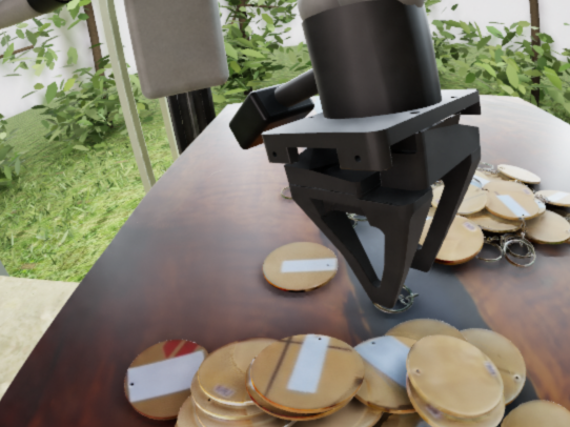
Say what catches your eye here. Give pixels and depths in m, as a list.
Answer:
- wooden tag [282,367]: 0.143 m

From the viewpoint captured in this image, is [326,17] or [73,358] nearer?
[326,17]

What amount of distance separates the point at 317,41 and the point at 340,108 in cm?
3.0

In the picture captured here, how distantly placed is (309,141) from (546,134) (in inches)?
20.01

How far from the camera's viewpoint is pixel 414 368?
0.431ft

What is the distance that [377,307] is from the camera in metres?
0.191

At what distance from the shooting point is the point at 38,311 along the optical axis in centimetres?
123.1

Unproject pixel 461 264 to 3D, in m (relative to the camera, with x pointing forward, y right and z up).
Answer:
(0.215, 0.121, -0.034)

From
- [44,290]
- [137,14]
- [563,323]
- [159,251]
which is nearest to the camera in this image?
[563,323]

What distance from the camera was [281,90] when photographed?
0.628 feet

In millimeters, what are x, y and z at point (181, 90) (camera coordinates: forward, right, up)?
(593, -190, 228)

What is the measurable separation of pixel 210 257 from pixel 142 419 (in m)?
0.133

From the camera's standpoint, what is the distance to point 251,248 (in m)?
0.256

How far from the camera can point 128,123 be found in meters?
1.343

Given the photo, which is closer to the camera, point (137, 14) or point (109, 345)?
point (109, 345)

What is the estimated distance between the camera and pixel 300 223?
10.98 inches

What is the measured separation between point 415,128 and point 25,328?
163.8cm

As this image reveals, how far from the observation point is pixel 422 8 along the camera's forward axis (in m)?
0.119
